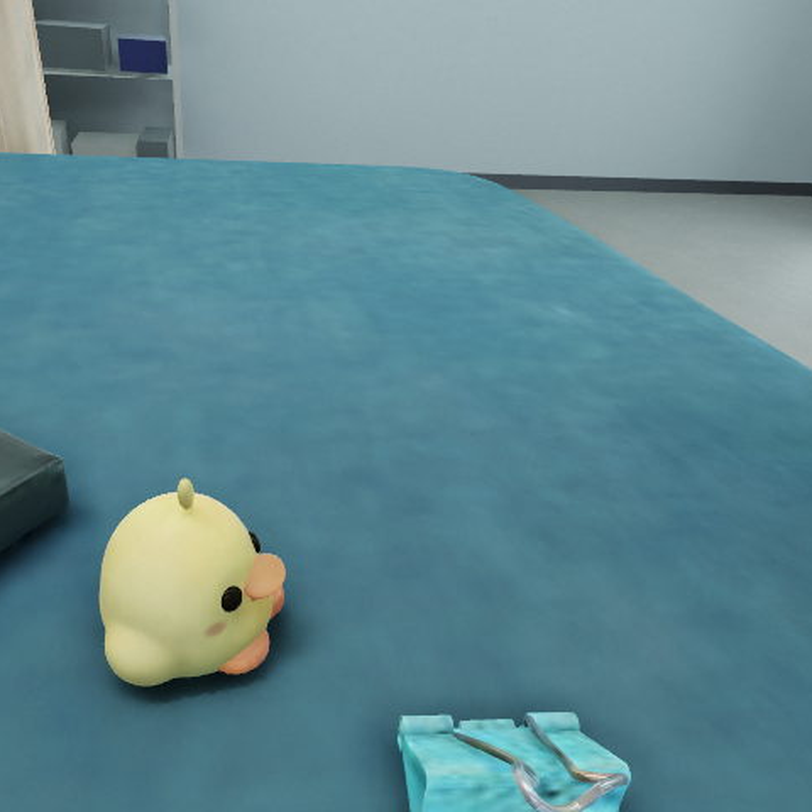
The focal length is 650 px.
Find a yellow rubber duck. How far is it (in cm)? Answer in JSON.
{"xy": [183, 618], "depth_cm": 11.2}
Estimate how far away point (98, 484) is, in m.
0.168
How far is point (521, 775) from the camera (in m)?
0.078
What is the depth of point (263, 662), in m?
0.127
